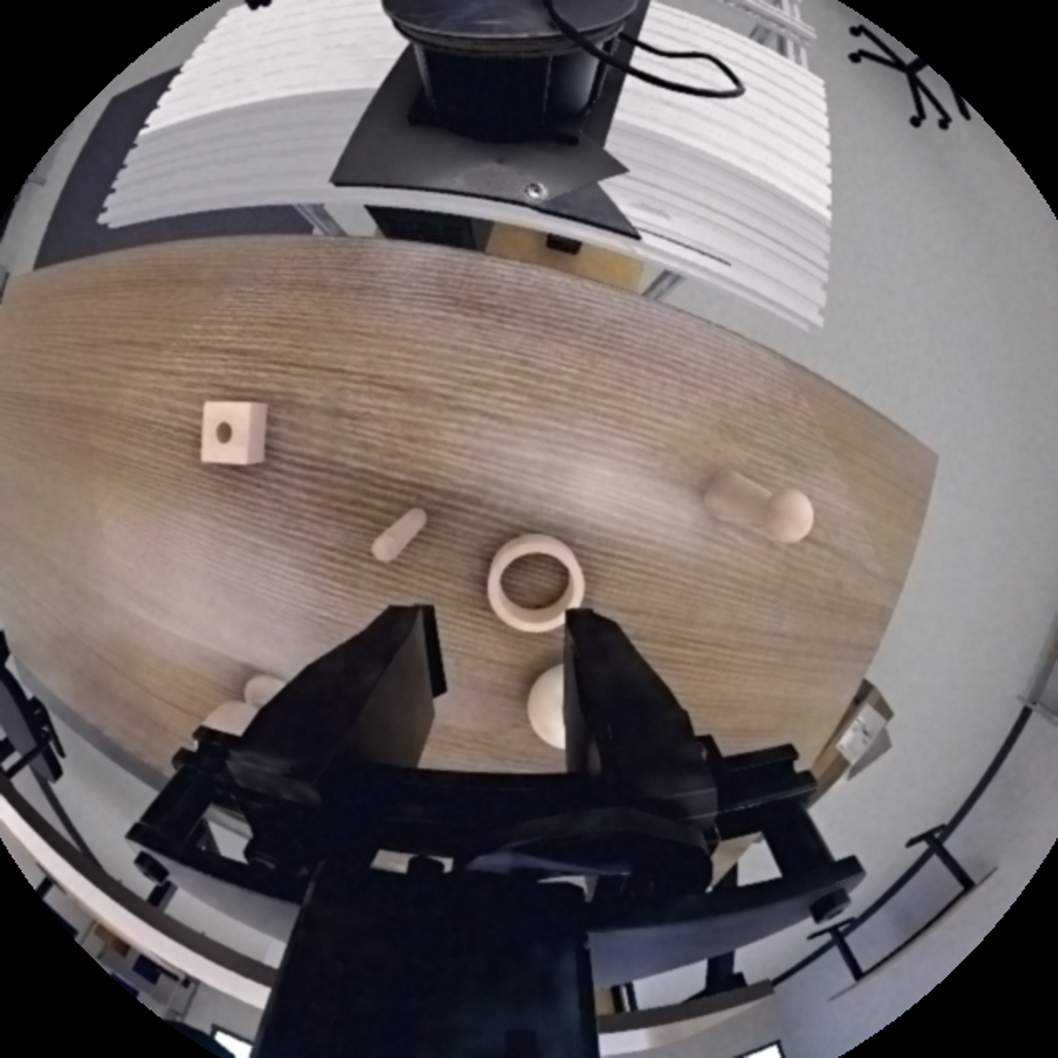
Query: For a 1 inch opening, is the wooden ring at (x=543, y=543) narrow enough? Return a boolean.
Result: False
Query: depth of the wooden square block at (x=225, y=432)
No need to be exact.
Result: 16 centimetres.
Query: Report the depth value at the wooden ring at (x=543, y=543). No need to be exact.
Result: 17 centimetres.
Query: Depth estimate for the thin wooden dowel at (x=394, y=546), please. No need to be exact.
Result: 13 centimetres.
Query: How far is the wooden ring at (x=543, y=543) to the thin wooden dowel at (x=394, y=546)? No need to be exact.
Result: 6 centimetres.
